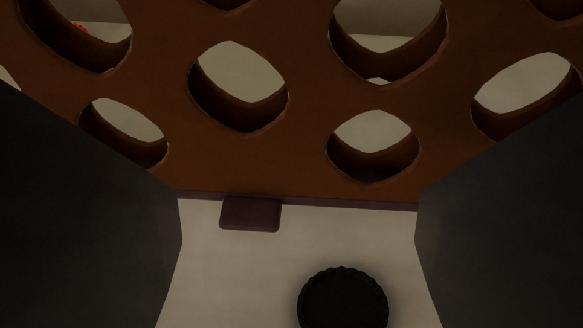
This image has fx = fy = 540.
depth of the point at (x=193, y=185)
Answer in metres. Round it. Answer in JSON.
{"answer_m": 0.16}
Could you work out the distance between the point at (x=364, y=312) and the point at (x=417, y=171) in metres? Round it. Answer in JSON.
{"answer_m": 0.06}
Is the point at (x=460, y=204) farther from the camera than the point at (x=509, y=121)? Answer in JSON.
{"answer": false}
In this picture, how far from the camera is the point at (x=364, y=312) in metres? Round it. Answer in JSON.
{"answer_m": 0.18}
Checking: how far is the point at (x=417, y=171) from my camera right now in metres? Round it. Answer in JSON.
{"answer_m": 0.15}
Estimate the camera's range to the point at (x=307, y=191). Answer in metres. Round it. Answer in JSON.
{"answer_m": 0.16}
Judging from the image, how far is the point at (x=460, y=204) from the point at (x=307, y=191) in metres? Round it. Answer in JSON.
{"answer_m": 0.09}
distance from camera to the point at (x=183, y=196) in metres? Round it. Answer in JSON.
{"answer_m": 0.17}
